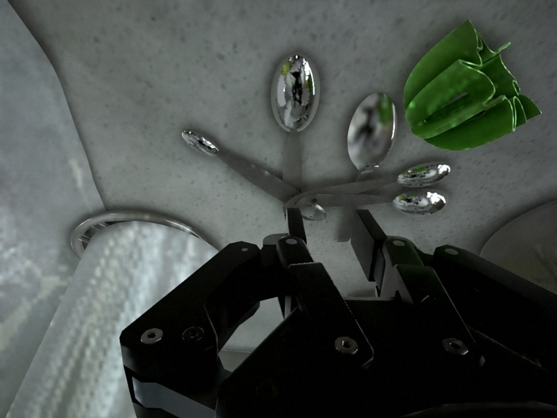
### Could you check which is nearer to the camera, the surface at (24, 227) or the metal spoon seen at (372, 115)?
The metal spoon seen at (372, 115).

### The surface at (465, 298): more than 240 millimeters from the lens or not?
No.

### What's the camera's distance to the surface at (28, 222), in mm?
272 millimeters.

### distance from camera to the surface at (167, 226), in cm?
27.8 centimeters.

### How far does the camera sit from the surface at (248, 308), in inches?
4.7 inches.

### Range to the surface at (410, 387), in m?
0.069 meters.

